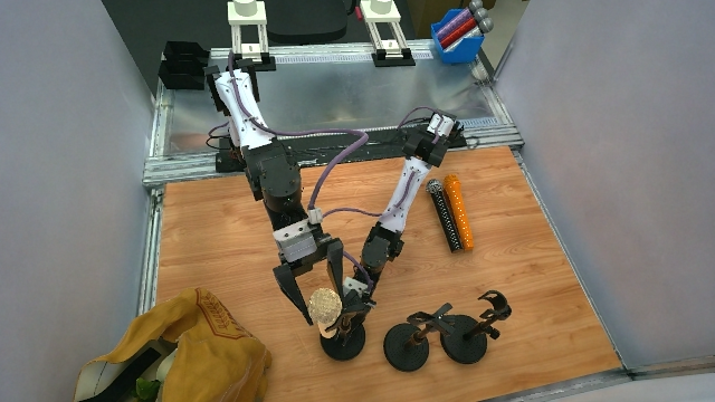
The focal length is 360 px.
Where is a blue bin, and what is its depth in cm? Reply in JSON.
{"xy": [472, 46], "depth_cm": 137.1}
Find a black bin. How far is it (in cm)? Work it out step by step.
Position in the image: (186, 69)
Opposite edges: (182, 60), (182, 89)
Size in the image = 89 - 60 = 29 px
Real size: about 9.7 cm
Depth = focal length * real size / size in the image = 360 * 9.7 / 29 = 120.4 cm
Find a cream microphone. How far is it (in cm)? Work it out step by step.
Position in the image: (325, 312)
Opposite edges: (307, 308), (338, 315)
Size in the image = sqrt((338 - 307)^2 + (315 - 308)^2) = 32 px
Real size: about 4.6 cm
Depth = focal length * real size / size in the image = 360 * 4.6 / 32 = 51.7 cm
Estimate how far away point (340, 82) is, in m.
1.323
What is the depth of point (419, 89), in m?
1.335
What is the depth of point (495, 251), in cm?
102.3
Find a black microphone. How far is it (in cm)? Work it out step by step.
Position in the image: (434, 183)
Opposite edges: (431, 178), (455, 253)
Size in the image = sqrt((455 - 431)^2 + (253 - 178)^2) = 79 px
Real size: about 23.4 cm
Depth = focal length * real size / size in the image = 360 * 23.4 / 79 = 106.6 cm
